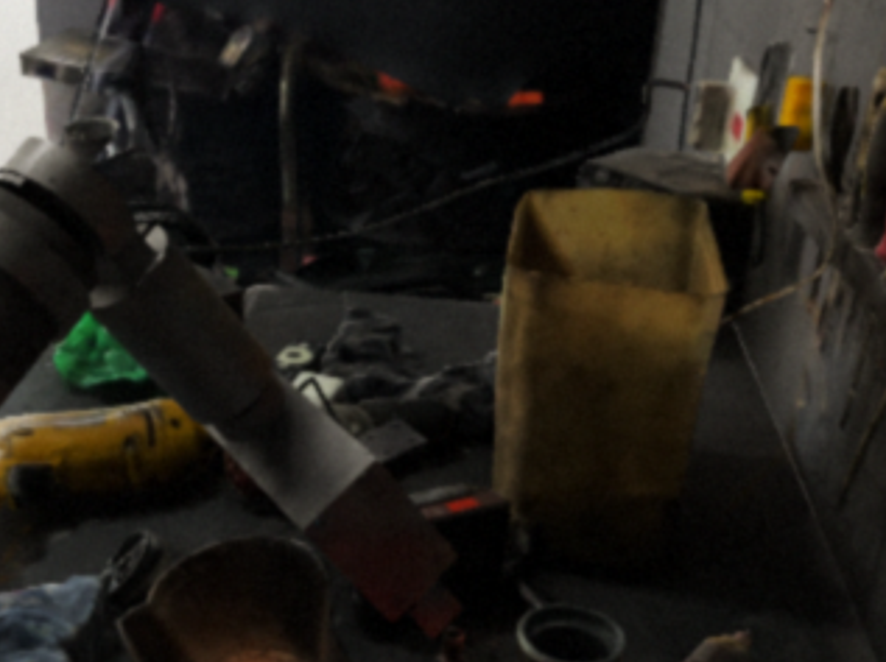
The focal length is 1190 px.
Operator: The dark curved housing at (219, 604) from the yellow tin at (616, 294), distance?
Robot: About 31.0 centimetres, straight-line.
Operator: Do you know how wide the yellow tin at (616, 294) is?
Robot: Best guess: 13.3 centimetres.
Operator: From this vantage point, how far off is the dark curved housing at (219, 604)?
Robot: That's 71.7 centimetres.
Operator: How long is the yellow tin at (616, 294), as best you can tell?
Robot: around 28.5 centimetres
